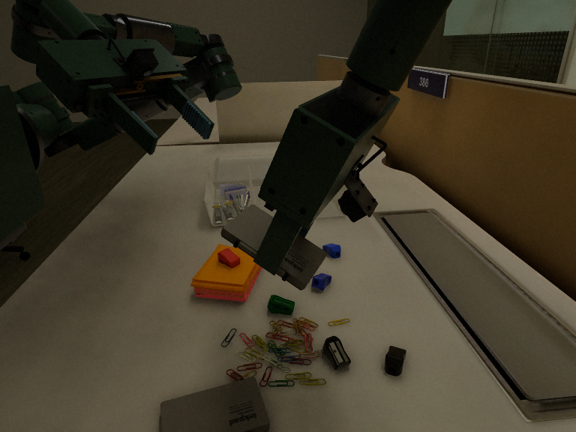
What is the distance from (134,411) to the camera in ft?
1.254

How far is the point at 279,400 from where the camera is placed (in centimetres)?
39.1

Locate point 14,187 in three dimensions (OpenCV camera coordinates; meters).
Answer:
(-0.417, -0.044, 0.584)

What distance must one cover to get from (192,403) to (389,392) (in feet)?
0.658

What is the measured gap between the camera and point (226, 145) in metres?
1.401

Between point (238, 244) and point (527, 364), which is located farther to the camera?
point (527, 364)

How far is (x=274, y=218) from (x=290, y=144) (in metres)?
0.092

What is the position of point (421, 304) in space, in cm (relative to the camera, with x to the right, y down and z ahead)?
(18.6, 12.2, 53.0)

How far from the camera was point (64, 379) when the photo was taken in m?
0.421

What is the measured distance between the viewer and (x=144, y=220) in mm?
802

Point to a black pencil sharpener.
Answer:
(397, 363)

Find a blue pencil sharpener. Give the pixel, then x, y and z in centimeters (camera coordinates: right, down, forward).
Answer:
(319, 282), at (4.6, 9.6, 55.4)

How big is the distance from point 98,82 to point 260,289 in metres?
0.340

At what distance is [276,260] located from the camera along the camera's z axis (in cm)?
34.0

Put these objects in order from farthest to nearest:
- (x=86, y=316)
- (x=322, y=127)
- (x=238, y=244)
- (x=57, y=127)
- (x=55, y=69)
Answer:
(x=57, y=127), (x=86, y=316), (x=55, y=69), (x=238, y=244), (x=322, y=127)

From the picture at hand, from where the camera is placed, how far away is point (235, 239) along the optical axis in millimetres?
361

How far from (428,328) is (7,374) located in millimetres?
496

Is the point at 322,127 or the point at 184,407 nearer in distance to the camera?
the point at 322,127

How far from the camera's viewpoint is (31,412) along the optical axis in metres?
0.383
